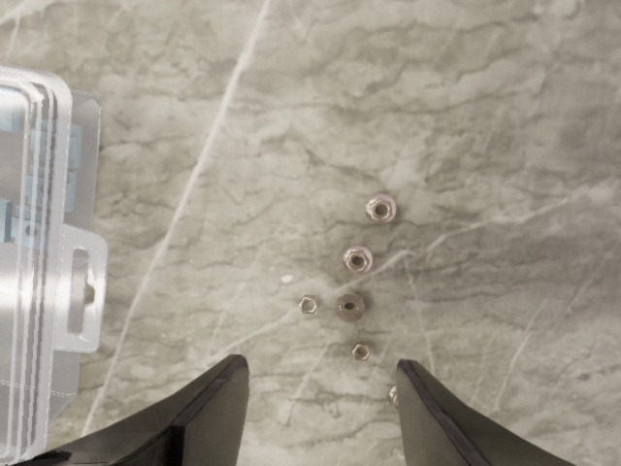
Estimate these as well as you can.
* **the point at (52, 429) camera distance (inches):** 8.6
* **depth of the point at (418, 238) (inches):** 7.5
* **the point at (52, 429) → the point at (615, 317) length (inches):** 9.3
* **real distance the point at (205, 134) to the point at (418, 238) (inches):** 3.5
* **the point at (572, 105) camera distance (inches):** 6.9
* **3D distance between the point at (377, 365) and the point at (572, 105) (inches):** 4.7
